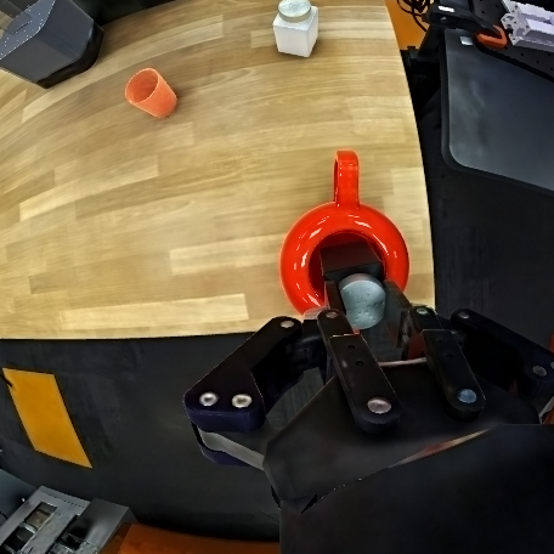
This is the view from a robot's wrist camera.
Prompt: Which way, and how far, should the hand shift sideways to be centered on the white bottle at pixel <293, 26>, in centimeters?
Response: Roughly 4.0 cm left.

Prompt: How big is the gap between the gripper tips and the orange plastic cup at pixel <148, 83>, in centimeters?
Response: About 30.1 cm straight-line.

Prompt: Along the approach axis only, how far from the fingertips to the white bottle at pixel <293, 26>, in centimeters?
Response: Estimated 13.1 cm.

